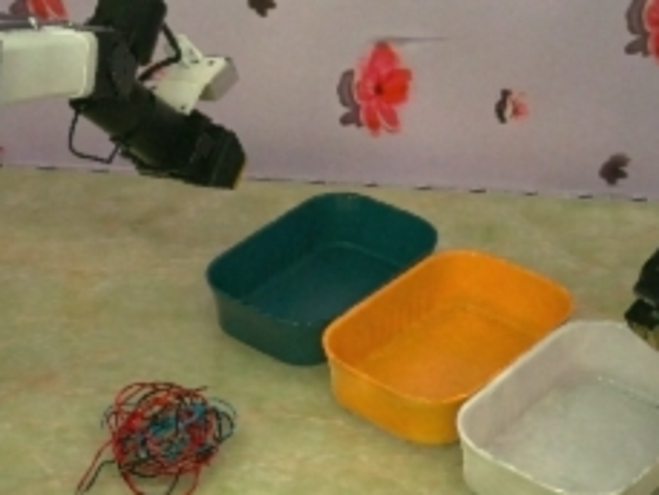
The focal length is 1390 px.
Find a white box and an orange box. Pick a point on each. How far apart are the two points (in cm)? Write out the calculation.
White box: at (548, 436), depth ≈ 129.4 cm
Orange box: at (404, 381), depth ≈ 136.9 cm
Difference across the image ≈ 13.1 cm
Depth difference = 136.9 − 129.4 = 7.5 cm
Distance = √(difference across the image² + depth difference²) = √(13.1² + 7.5²) = 15.1 cm
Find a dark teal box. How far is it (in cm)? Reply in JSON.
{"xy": [286, 257], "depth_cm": 152.9}
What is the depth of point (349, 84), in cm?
165.9
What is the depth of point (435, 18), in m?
1.59
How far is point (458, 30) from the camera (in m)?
1.59
